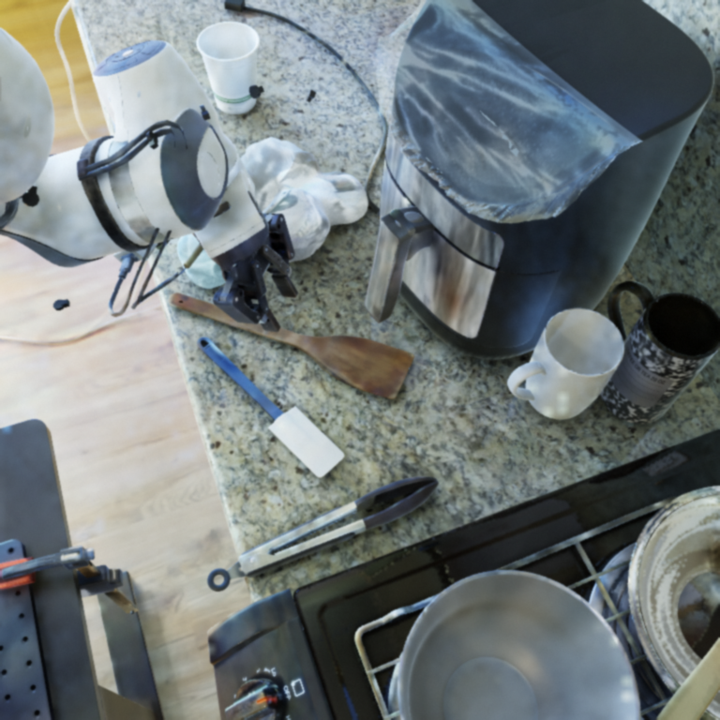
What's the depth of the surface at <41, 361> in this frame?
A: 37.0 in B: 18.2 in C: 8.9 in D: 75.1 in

D

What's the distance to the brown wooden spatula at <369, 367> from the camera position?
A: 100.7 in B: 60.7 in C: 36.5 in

C

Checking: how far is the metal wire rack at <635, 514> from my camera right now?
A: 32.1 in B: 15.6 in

A

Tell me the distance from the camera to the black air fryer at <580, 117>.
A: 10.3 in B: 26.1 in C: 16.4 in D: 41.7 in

B

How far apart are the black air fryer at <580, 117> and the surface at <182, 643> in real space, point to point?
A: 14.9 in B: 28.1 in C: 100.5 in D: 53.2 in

D

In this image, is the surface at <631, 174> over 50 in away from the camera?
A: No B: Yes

A

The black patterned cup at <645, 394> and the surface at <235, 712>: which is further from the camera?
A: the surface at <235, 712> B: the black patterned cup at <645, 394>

B

